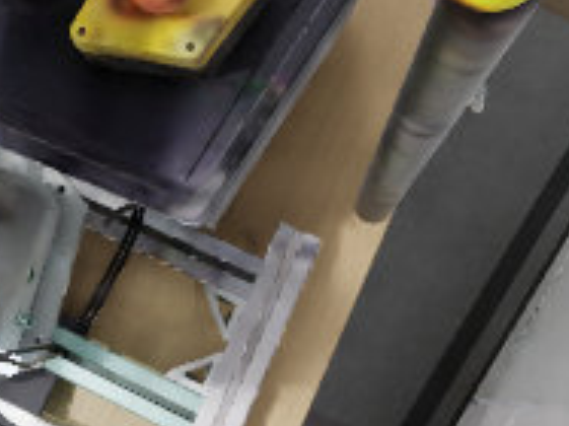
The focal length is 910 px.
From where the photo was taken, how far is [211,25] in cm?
57.9

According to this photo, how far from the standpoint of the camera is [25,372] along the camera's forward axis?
760 mm

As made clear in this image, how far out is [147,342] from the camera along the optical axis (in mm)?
799

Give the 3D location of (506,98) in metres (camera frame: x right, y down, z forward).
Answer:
(0.366, -0.193, 1.597)

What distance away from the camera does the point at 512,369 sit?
4.138 feet

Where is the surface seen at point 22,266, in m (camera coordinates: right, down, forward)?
(-0.209, 0.043, 0.706)

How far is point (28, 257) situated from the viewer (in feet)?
2.348

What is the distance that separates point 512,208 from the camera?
5.130 feet

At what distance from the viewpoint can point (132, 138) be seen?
0.625 metres

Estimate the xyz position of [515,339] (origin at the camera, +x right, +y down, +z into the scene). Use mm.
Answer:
(320, 177, 1354)

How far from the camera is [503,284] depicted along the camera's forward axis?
1540 millimetres

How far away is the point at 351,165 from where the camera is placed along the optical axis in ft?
2.697
